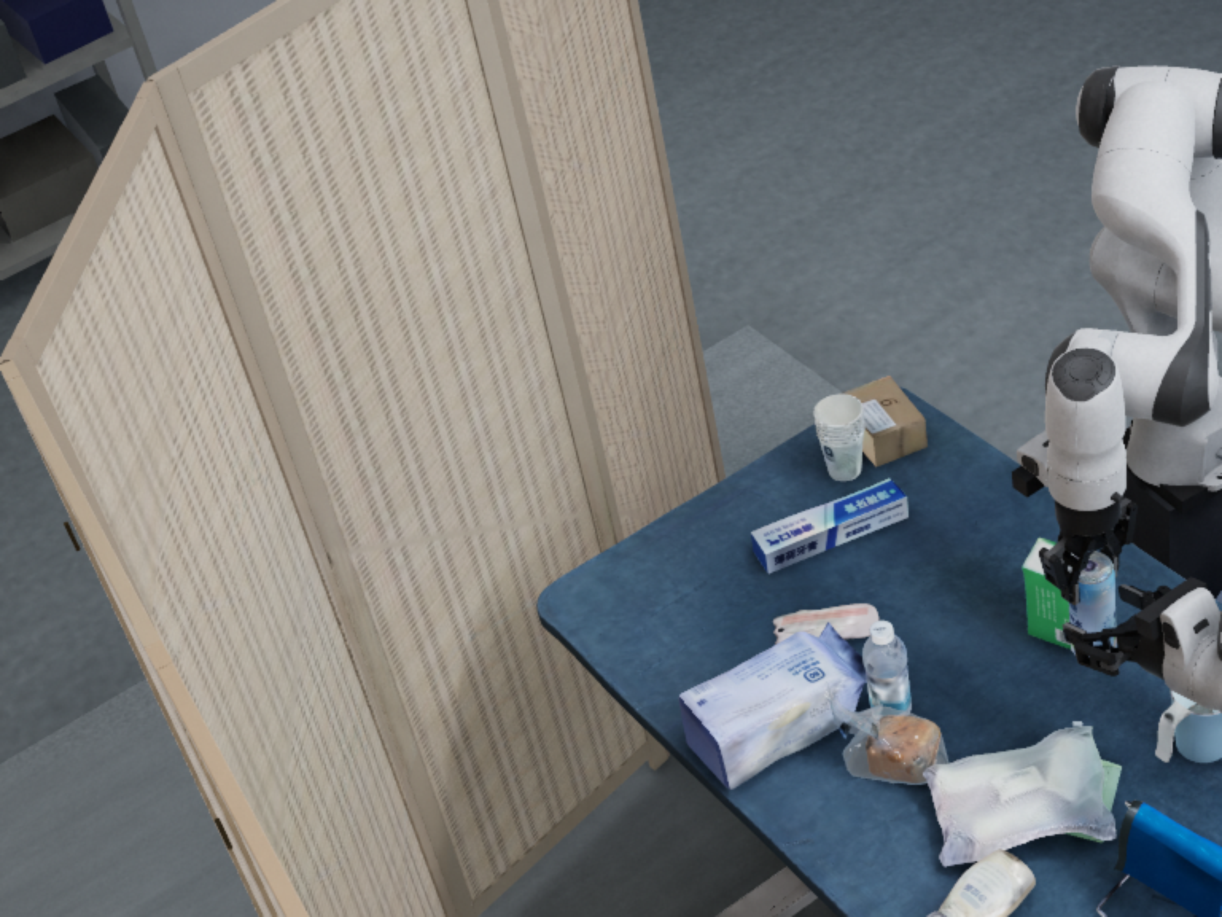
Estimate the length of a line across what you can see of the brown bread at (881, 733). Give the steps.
True size ≈ 9.6 cm
Opposite edges: (866, 778), (891, 708)
Size in the image = √((891 − 866)² + (778 − 708)²) = 74 px
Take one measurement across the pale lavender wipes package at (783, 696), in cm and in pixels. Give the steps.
True size ≈ 25.7 cm
Opposite edges: (692, 749), (859, 654)
Size in the image = √((859 − 692)² + (749 − 654)²) = 192 px
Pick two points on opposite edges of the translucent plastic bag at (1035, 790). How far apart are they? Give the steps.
True size ≈ 21.3 cm
Opposite edges: (935, 810), (1103, 778)
Size in the image = √((1103 − 935)² + (810 − 778)²) = 171 px
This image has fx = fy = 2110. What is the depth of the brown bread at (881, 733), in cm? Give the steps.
Distance from the camera = focal length × true size ÷ size in the image = 2110 × 9.6 ÷ 74 = 273.7 cm
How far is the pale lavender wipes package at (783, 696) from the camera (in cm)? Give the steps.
Distance from the camera = focal length × true size ÷ size in the image = 2110 × 25.7 ÷ 192 = 282.4 cm
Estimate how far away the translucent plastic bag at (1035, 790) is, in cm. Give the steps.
Distance from the camera = focal length × true size ÷ size in the image = 2110 × 21.3 ÷ 171 = 262.8 cm
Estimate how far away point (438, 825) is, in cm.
341.1
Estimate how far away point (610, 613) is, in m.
3.067
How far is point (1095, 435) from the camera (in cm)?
232.6
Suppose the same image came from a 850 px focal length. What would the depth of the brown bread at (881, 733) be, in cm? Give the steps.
Distance from the camera = focal length × true size ÷ size in the image = 850 × 9.6 ÷ 74 = 110.3 cm
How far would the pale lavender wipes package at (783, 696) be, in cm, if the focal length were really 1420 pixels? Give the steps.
Distance from the camera = focal length × true size ÷ size in the image = 1420 × 25.7 ÷ 192 = 190.1 cm
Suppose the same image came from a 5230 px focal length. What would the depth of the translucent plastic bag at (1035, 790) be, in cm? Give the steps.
Distance from the camera = focal length × true size ÷ size in the image = 5230 × 21.3 ÷ 171 = 651.5 cm
